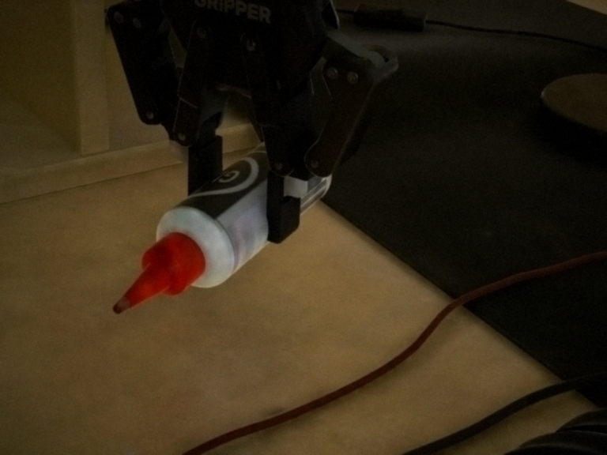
the black inline cable module near 393,13 depth (from camera): 33.9 inches
measured depth of the glue bottle near 219,203: 19.3 inches
the surface at 324,415 depth from viewpoint: 17.9 inches
the black inline cable module near 393,13 to the glue bottle near 219,203 straight line: 16.5 inches
point-to-point distance the surface at 310,6–the red cable near 394,362: 6.3 inches
real distance the surface at 353,135 to the surface at 324,415: 4.8 inches
distance camera to the red cable near 394,362: 19.1 inches
